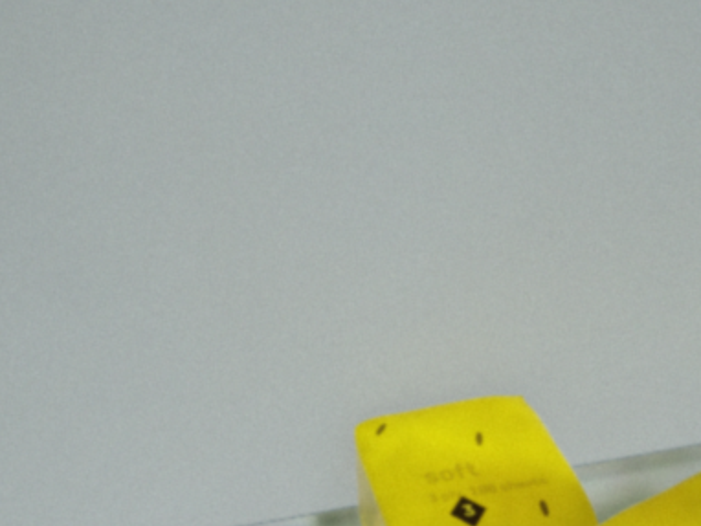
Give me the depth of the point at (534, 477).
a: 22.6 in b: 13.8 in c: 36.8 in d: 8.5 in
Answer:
a
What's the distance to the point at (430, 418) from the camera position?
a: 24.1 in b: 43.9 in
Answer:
a
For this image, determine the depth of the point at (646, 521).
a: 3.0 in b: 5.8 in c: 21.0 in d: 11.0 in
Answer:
c
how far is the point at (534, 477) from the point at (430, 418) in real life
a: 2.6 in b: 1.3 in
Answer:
a
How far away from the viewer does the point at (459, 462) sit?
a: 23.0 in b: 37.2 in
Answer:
a
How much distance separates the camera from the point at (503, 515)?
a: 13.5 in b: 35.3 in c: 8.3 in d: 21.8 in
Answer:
d
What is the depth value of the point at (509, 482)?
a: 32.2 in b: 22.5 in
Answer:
b
